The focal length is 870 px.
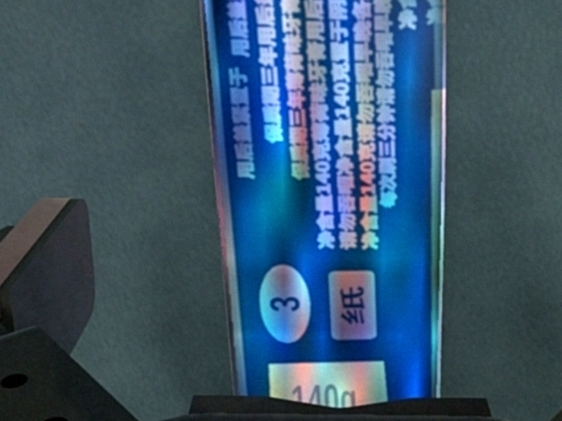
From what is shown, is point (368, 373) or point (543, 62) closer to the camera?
point (368, 373)

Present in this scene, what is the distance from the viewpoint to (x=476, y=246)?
0.748 ft

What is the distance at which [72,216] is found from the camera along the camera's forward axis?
0.465ft

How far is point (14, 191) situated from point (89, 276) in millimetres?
86

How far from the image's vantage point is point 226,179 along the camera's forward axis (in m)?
0.171

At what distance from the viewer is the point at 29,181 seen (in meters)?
0.228

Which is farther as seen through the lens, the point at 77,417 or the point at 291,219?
the point at 291,219

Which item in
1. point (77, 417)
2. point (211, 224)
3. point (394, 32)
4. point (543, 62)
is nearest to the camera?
point (77, 417)

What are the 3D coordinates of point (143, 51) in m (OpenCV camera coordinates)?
(-0.034, -0.039, 0.214)

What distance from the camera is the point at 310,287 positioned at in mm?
178

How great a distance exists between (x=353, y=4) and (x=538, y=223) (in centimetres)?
9.6

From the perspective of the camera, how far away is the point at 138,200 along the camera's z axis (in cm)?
22.8

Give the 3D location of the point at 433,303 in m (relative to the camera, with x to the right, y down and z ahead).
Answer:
(0.031, 0.019, 0.178)

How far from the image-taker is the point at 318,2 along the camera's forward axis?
0.516 feet

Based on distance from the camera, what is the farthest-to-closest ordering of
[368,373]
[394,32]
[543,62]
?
[543,62] → [368,373] → [394,32]

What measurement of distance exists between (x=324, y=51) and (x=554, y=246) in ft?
0.329

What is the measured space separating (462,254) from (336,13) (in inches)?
3.69

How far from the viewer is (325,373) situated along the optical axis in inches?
7.31

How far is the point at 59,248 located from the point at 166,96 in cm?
8.9

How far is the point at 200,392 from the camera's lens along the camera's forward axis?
0.815 feet

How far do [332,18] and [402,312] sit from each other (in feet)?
0.204

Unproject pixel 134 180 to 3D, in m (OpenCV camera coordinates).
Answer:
(-0.038, -0.008, 0.226)
